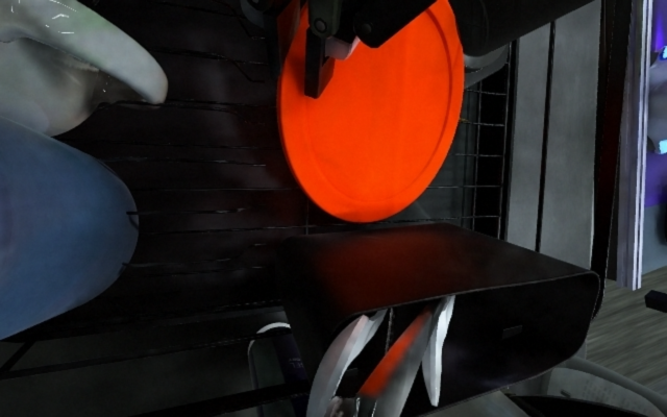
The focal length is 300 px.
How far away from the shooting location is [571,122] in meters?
0.372

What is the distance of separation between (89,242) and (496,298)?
0.775ft

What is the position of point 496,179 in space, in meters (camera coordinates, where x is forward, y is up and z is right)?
(0.282, 0.027, 0.152)

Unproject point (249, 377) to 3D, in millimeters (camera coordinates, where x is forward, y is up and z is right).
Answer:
(262, -146, -72)

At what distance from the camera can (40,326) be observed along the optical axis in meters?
0.170

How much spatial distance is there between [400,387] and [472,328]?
14.6 cm

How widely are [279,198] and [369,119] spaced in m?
0.093

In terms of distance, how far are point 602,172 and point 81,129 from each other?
1.152 feet

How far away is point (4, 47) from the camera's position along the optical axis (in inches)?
3.71

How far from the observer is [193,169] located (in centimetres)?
21.6

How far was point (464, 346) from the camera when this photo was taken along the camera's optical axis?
17.5 centimetres

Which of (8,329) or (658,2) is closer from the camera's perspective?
(8,329)

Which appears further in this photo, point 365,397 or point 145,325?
point 145,325

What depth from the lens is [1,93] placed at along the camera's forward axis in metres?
0.106

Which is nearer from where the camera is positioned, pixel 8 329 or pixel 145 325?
pixel 8 329

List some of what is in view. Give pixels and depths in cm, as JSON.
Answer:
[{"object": "plastic spoon", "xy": [343, 348], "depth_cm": 8.5}]

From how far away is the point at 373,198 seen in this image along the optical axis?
216 mm

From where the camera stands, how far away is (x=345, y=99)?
0.581 ft
